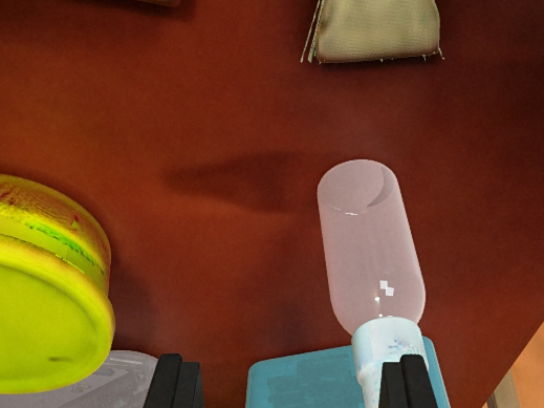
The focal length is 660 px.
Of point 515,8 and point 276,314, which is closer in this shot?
point 515,8

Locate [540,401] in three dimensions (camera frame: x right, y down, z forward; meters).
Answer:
(0.603, 0.441, 1.499)

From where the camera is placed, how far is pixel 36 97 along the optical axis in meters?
0.223

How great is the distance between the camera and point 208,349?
0.338 m

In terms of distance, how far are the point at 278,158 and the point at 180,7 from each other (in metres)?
0.069

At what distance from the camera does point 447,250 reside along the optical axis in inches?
11.13

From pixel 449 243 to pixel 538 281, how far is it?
0.053m

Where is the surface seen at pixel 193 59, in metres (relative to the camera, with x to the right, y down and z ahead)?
(-0.025, -0.047, 0.212)

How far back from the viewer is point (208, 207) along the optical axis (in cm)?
26.3

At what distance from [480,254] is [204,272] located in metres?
0.119

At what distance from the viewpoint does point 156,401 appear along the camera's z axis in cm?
11.0

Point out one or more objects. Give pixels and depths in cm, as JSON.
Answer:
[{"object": "translucent pink bottle", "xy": [355, 249], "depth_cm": 21.5}]

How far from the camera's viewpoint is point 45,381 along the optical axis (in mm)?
278

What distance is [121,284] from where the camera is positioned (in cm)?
29.8

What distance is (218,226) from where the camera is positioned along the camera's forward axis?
0.888ft

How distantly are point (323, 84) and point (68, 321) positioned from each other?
12.6 cm

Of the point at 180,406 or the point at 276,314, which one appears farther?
the point at 276,314
